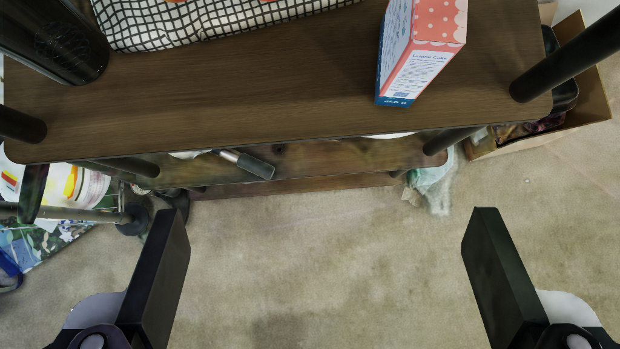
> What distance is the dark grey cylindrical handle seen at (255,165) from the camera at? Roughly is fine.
Approx. 0.77 metres.
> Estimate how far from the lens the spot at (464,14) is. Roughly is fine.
Approx. 0.30 metres.
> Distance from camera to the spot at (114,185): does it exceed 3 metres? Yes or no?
No.
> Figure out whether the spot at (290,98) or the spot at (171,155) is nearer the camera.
The spot at (290,98).
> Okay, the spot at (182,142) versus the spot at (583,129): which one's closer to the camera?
The spot at (182,142).
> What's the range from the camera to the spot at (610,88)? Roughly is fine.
Approx. 1.23 metres.
